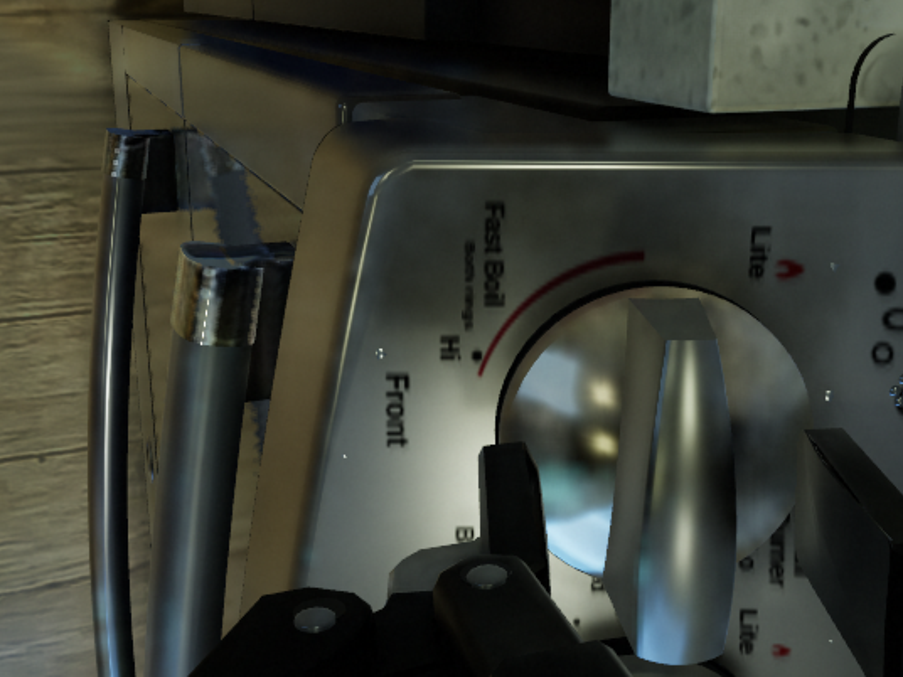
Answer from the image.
range to point 341,485 from gripper tips: 59 mm
range to the range knob at 598,398 from gripper tips: 17 mm
range to point 603,143 from gripper tips: 61 mm
